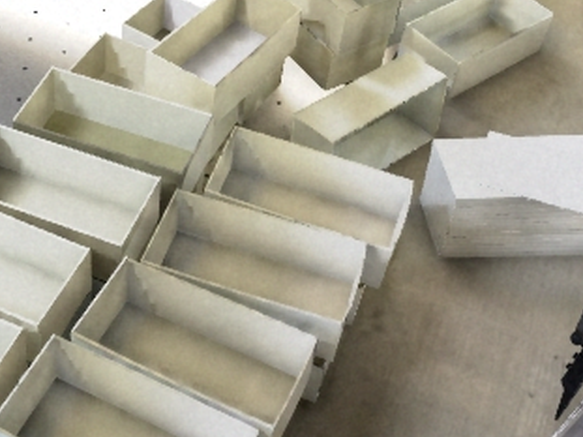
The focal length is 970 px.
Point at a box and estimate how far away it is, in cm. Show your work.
Position in the image: (261, 349)
Edges: (92, 302), (296, 404)
Size in the image = √((296 - 92)² + (404 - 302)²) = 228 px
True size ≈ 16.2 cm
Distance from the camera = focal length × true size / size in the image = 970 × 16.2 / 228 = 68.9 cm
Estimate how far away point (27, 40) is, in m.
1.055
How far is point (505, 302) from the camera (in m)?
0.846
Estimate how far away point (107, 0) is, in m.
1.115
